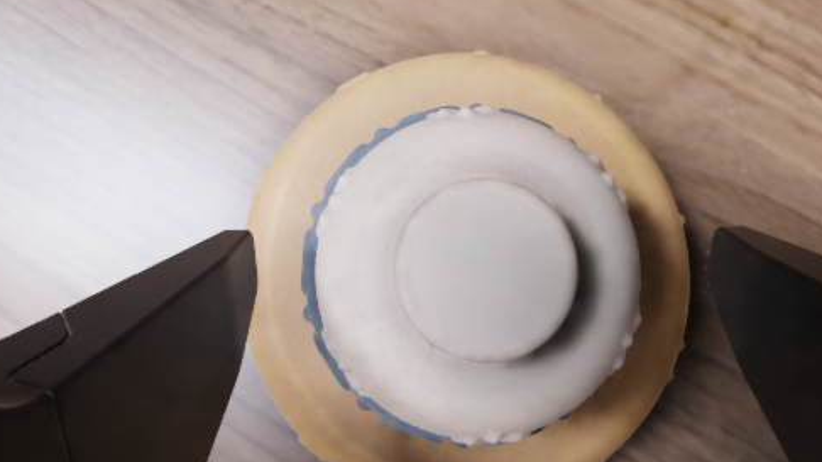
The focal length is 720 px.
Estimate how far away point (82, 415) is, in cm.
6.4
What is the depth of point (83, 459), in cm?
6.5
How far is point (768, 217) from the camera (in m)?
0.165
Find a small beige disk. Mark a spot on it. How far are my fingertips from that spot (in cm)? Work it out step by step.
Where the fingertips would meet: at (483, 260), depth: about 11.3 cm
Small beige disk: at (454, 215), depth: about 10.0 cm
Forward = object depth - fingertip depth = 10.0 - 11.3 = -1.3 cm
Right of the fingertips: about -0.5 cm
Down from the fingertips: about -0.8 cm
Straight-line distance = sqrt(forward^2 + right^2 + down^2) = sqrt((-1.3)^2 + (-0.5)^2 + (-0.8)^2) = 1.6 cm
